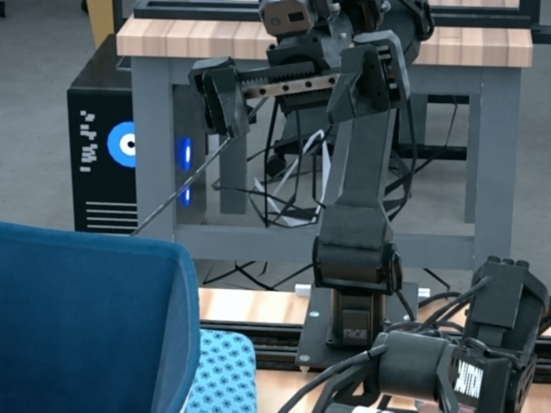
What's the spatial distance between point x=158, y=90 and point x=310, y=40? Answer in m. Digits only.
1.67

what depth is point x=311, y=370 at
Answer in m. Digits only.
1.65

What is the depth value of point x=310, y=40? Answer in m. Digits only.
1.28

Range to point x=158, y=90? Answer in m. Digits only.
2.93

Looking at this photo, what's the depth of point x=66, y=267? Answer in m. Digits only.
1.35

